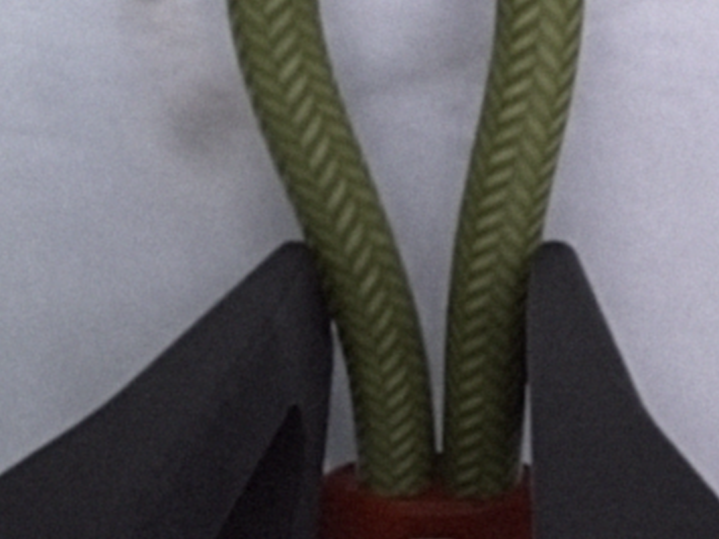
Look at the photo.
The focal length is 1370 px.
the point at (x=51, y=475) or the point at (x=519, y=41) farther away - The point at (x=519, y=41).
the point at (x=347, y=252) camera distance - 0.119 meters.
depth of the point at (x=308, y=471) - 0.121 meters.
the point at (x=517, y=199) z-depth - 0.114 meters.
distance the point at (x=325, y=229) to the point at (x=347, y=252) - 0.003 meters.
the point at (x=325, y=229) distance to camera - 0.119 meters.
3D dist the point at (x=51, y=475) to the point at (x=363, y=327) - 0.041 meters.
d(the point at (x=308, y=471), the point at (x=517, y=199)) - 0.030 meters.
